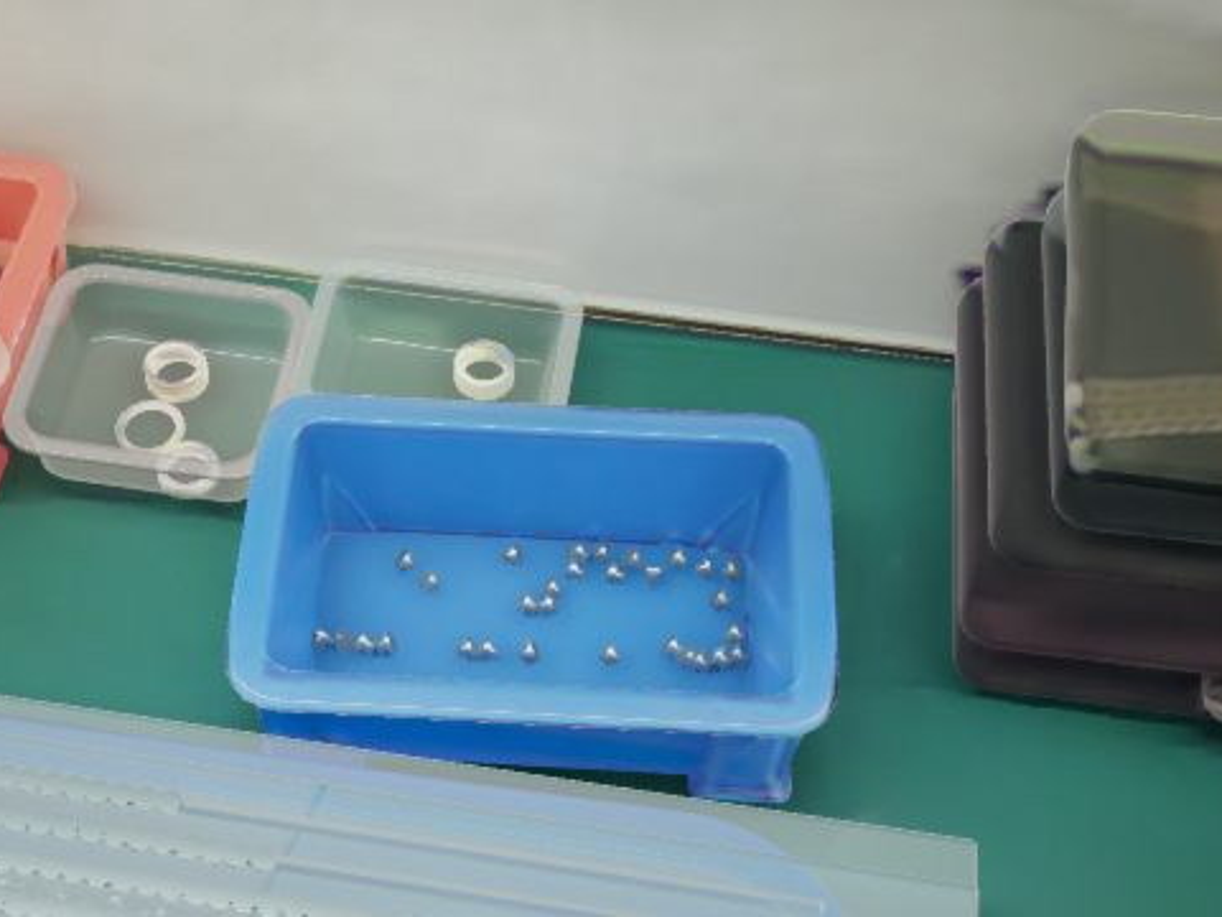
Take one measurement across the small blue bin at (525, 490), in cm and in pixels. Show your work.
Physical span ≈ 15.1 cm
Opposite edges: (236, 575), (834, 612)
Span in the image = √((834 - 236)² + (612 - 575)²) = 599 px
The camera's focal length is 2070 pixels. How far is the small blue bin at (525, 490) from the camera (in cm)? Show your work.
Depth = focal length × physical span / span in the image = 2070 × 15.1 / 599 = 52.2 cm
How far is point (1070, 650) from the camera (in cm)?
52.8
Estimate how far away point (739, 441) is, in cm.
55.2
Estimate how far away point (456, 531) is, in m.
0.59
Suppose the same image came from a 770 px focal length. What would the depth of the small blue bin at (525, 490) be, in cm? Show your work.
Depth = focal length × physical span / span in the image = 770 × 15.1 / 599 = 19.4 cm
